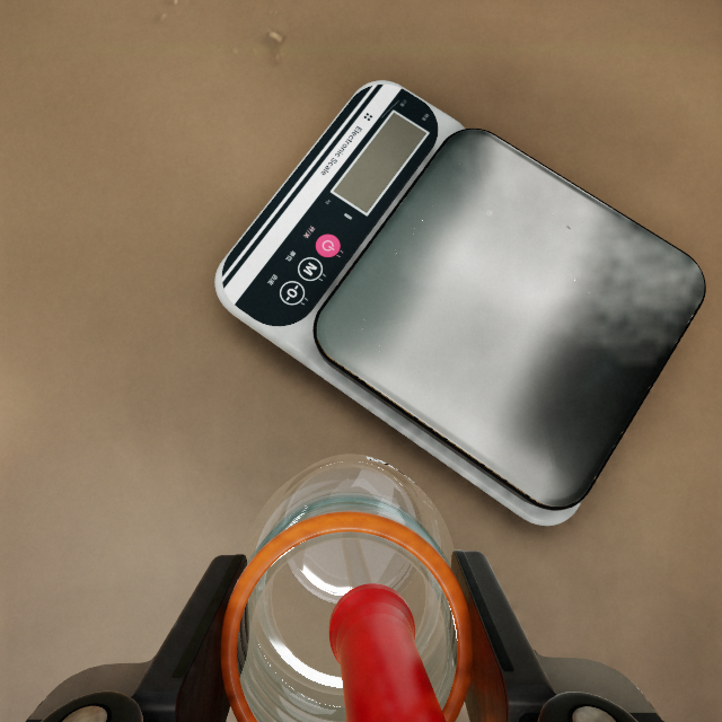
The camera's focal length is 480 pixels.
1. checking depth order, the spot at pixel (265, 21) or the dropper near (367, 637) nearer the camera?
dropper near (367, 637)
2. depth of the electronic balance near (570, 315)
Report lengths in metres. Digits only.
0.214
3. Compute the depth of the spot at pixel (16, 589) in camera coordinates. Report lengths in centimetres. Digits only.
22.3
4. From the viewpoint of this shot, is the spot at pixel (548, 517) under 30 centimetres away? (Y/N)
Y.
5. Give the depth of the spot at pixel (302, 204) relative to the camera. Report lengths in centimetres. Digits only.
23.1
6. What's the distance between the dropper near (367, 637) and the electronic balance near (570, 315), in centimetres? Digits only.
17.6
